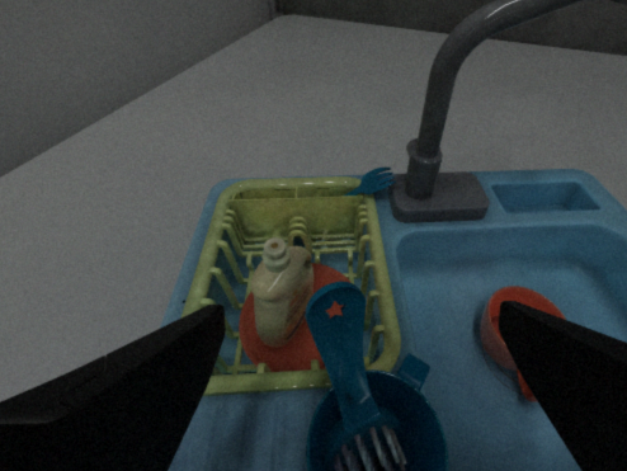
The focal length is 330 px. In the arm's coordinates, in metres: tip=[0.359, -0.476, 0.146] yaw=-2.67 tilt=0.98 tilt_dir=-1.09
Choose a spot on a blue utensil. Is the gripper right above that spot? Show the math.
Blue utensil: at (343, 442)
Going straight down, the gripper lands at: (357, 385)
Error right in the picture: about -0.007 m
Error up in the picture: about -0.020 m
Picture right, in the arm's axes = (cos(yaw), sin(yaw)) = (cos(-2.67), sin(-2.67)) = (-0.891, -0.454)
Picture up, in the arm's axes = (-sin(yaw), cos(yaw)) = (0.454, -0.891)
Move = error right * picture right + error up * picture up = -0.007 * (-0.891, -0.454) + (-0.020) * (0.454, -0.891) = (-0.003, 0.021) m
New position = tip + move = (0.359, -0.476) + (-0.003, 0.021) = (0.356, -0.455) m
Length of the move = sqrt((-0.003)^2 + 0.021^2) = 0.021 m
Lined up (within 0.02 m)? 0.021 >= 0.02, so no
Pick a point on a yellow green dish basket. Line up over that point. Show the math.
Yellow green dish basket: at (265, 203)
Going straight down, the gripper lands at: (357, 385)
Error right in the picture: about -0.074 m
Error up in the picture: about 0.161 m
Picture right, in the arm's axes = (cos(yaw), sin(yaw)) = (cos(-2.67), sin(-2.67)) = (-0.891, -0.454)
Picture up, in the arm's axes = (-sin(yaw), cos(yaw)) = (0.454, -0.891)
Move = error right * picture right + error up * picture up = -0.074 * (-0.891, -0.454) + 0.161 * (0.454, -0.891) = (0.139, -0.110) m
New position = tip + move = (0.359, -0.476) + (0.139, -0.110) = (0.498, -0.586) m
Length of the move = sqrt(0.139^2 + (-0.110)^2) = 0.177 m
Already lined up (within 0.02 m)? 0.177 >= 0.02, so no
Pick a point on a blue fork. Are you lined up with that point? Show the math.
Blue fork: at (369, 185)
Going straight down, the gripper lands at: (357, 385)
Error right in the picture: about 0.020 m
Error up in the picture: about 0.172 m
Picture right, in the arm's axes = (cos(yaw), sin(yaw)) = (cos(-2.67), sin(-2.67)) = (-0.891, -0.454)
Picture up, in the arm's axes = (-sin(yaw), cos(yaw)) = (0.454, -0.891)
Move = error right * picture right + error up * picture up = 0.020 * (-0.891, -0.454) + 0.172 * (0.454, -0.891) = (0.060, -0.162) m
New position = tip + move = (0.359, -0.476) + (0.060, -0.162) = (0.419, -0.638) m
Length of the move = sqrt(0.060^2 + (-0.162)^2) = 0.173 m
Lined up (within 0.02 m)? 0.173 >= 0.02, so no
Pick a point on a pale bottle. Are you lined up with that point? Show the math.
Pale bottle: at (288, 311)
Going straight down, the gripper lands at: (357, 385)
Error right in the picture: about -0.044 m
Error up in the picture: about 0.062 m
Picture right, in the arm's axes = (cos(yaw), sin(yaw)) = (cos(-2.67), sin(-2.67)) = (-0.891, -0.454)
Picture up, in the arm's axes = (-sin(yaw), cos(yaw)) = (0.454, -0.891)
Move = error right * picture right + error up * picture up = -0.044 * (-0.891, -0.454) + 0.062 * (0.454, -0.891) = (0.067, -0.035) m
New position = tip + move = (0.359, -0.476) + (0.067, -0.035) = (0.426, -0.511) m
Length of the move = sqrt(0.067^2 + (-0.035)^2) = 0.076 m
Lined up (within 0.02 m)? 0.076 >= 0.02, so no
